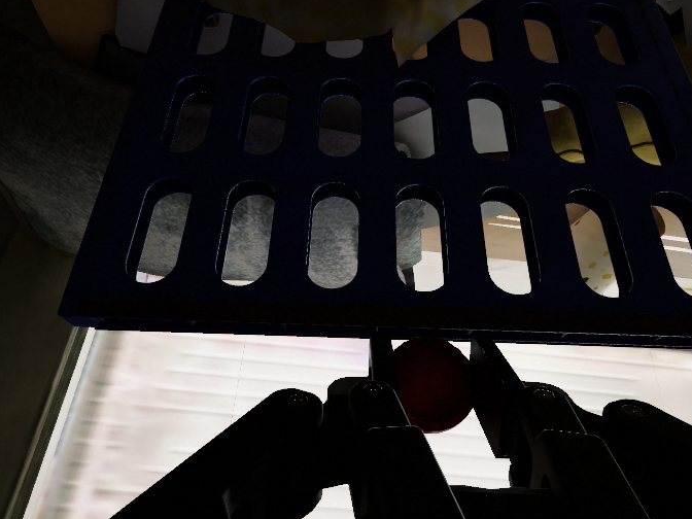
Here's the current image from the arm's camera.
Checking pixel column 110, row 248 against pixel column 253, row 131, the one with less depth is pixel column 110, row 248.
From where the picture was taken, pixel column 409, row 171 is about 0.200 metres away.
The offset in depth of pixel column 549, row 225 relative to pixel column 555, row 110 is -0.148 metres.
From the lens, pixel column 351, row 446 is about 0.113 metres away.
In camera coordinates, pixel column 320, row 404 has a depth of 0.113 metres.
